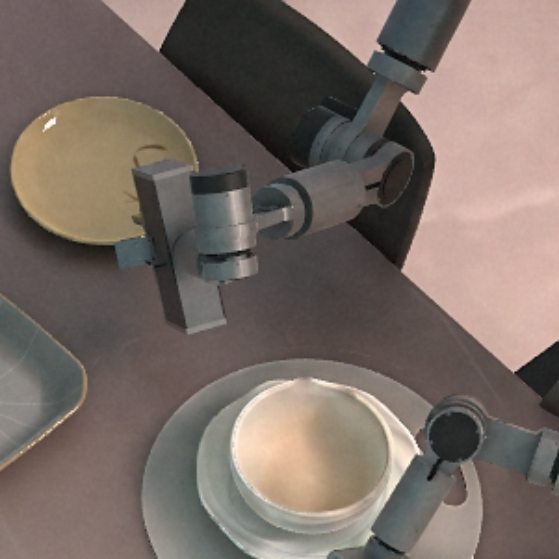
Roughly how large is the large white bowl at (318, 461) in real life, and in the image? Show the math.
Actual span ≈ 15.8 cm
Opposite edges: (230, 455), (393, 455)
Span in the image = 393 - 230 = 163 px
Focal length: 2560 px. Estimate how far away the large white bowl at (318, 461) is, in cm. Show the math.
Distance = focal length * actual span / span in the image = 2560 * 15.8 / 163 = 248.1 cm
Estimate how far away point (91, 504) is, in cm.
254.5
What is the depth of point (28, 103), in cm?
280.5
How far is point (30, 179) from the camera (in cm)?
273.7
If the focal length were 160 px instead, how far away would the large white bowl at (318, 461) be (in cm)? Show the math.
Distance = focal length * actual span / span in the image = 160 * 15.8 / 163 = 15.5 cm
